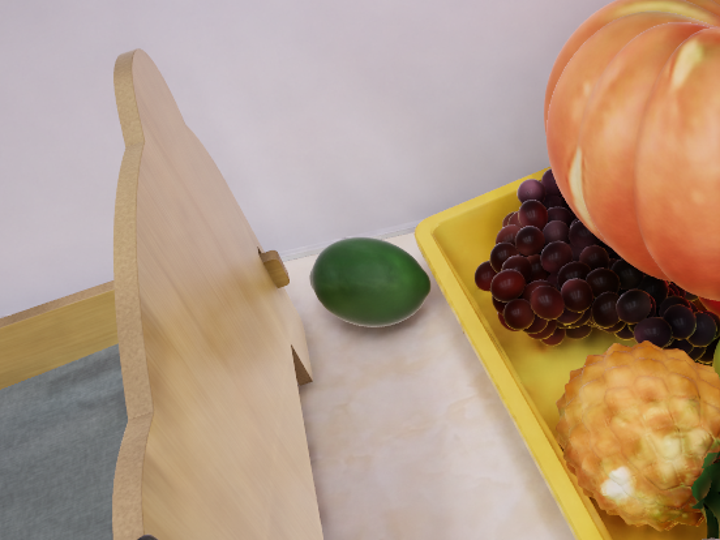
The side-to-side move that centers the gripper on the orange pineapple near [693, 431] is 11.1 cm to the right.
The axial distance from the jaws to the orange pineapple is 24.5 cm.
